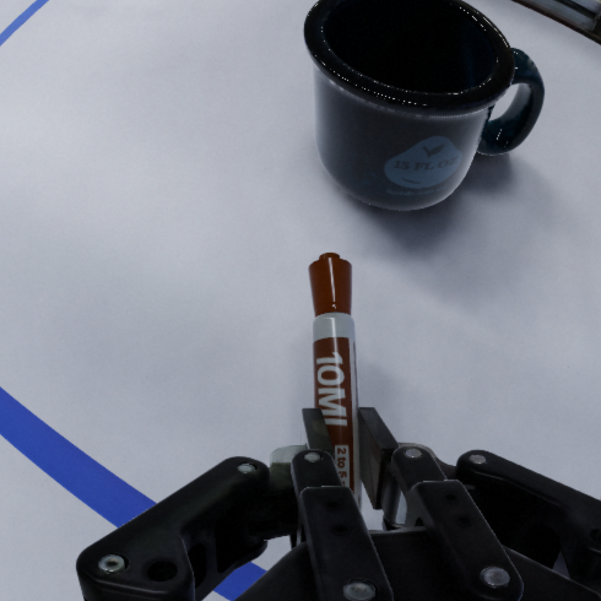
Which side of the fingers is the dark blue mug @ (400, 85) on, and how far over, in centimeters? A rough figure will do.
6 centimeters right
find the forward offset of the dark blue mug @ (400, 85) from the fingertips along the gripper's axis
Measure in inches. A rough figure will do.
5 inches
